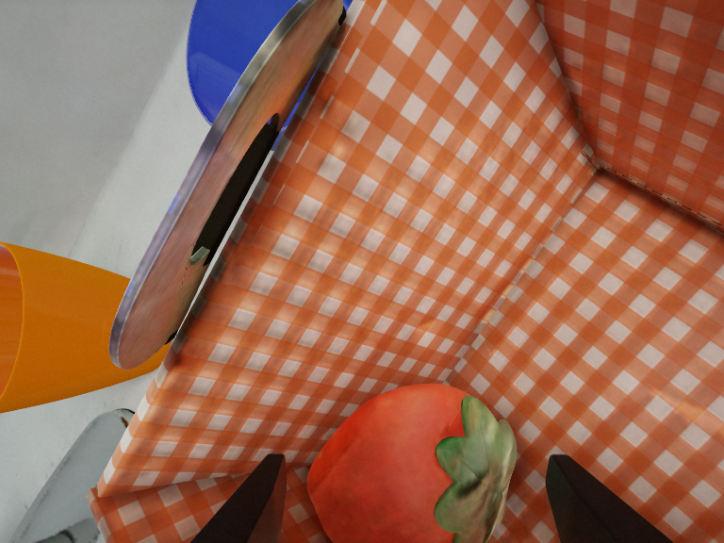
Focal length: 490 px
Of the point at (294, 377) and the point at (646, 4), the more remote from the camera is the point at (294, 377).
From the lens, the red-orange toy fruit at (382, 452) is about 0.123 metres away.
The depth of the point at (185, 178) is 0.069 metres.
In this image, the depth of the point at (261, 208) is roughly 0.107 metres.
The camera depth at the point at (287, 480) is 0.153 metres.
The camera depth at the point at (413, 460) is 0.122 metres.
Along the camera's viewing axis, the point at (427, 229) is 0.132 metres out.
